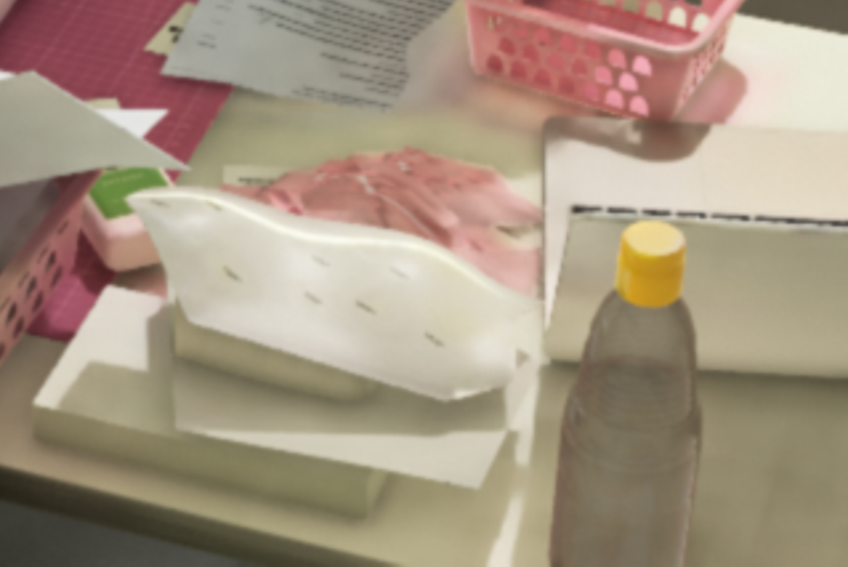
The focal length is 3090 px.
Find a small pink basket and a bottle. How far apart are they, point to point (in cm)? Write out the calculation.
Small pink basket: at (572, 41), depth ≈ 190.0 cm
Bottle: at (607, 424), depth ≈ 143.1 cm
Offset across the image ≈ 20.4 cm
Depth offset = 190.0 - 143.1 = 46.9 cm
Straight-line distance = √(offset across the image² + depth offset²) = √(20.4² + 46.9²) = 51.1 cm
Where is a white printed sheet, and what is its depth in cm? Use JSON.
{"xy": [277, 33], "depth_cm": 189.6}
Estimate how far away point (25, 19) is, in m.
1.92
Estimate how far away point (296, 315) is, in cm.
154.3
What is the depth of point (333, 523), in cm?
154.4
